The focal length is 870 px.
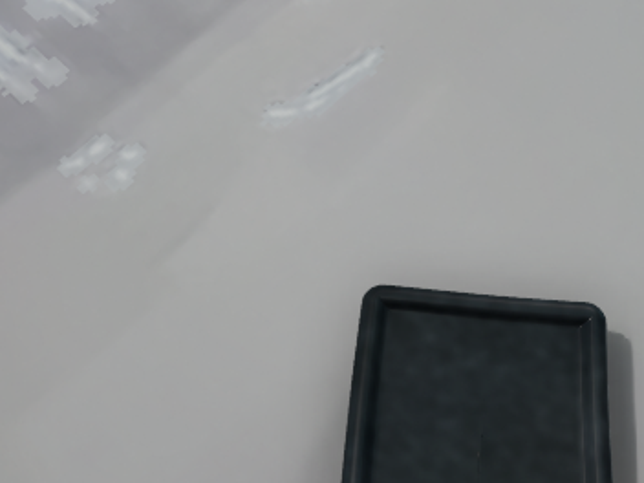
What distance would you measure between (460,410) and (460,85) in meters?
0.096

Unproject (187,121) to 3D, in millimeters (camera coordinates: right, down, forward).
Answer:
(-33, -30, 229)

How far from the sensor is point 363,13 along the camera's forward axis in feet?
0.777

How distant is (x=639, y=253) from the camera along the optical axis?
7.71 inches

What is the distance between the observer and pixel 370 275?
0.203 m

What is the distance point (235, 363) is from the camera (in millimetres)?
198

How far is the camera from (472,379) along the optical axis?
162 millimetres

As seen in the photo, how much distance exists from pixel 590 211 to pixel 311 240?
6.7cm

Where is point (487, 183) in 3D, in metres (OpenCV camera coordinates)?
(0.041, -0.014, 0.209)

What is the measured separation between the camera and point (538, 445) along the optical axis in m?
0.156

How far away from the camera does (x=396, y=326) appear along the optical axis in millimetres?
168

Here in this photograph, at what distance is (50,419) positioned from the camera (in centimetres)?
19.9

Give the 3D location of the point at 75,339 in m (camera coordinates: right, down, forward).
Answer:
(-0.055, 0.022, 0.206)

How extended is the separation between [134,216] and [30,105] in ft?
0.148

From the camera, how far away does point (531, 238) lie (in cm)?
20.1
